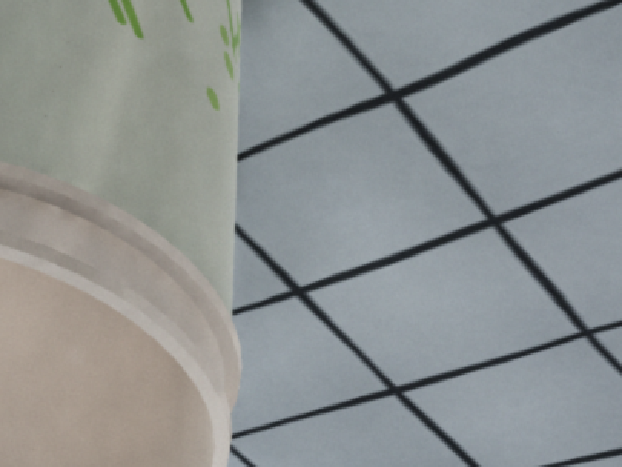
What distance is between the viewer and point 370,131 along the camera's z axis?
0.307 meters

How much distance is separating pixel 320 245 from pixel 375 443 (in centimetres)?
6.8

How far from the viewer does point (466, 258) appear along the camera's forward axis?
0.331 metres

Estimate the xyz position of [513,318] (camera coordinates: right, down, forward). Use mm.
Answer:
(40, 17, 343)

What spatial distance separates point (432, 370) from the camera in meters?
0.360

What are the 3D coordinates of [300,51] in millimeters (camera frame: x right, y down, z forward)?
(-2, -31, 294)

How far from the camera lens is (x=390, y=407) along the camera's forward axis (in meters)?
0.372

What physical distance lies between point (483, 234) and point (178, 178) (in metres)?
0.113

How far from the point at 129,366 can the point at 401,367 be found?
0.110m

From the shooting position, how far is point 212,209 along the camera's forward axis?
0.230 metres

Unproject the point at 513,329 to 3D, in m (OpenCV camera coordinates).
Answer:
(0.040, 0.019, 0.346)

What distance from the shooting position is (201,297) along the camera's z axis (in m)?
0.216

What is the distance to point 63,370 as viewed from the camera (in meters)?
0.265

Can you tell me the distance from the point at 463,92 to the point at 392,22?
2.0 cm

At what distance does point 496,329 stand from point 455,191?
4.2 cm

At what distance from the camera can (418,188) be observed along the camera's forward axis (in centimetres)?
31.7

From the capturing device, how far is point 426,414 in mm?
372
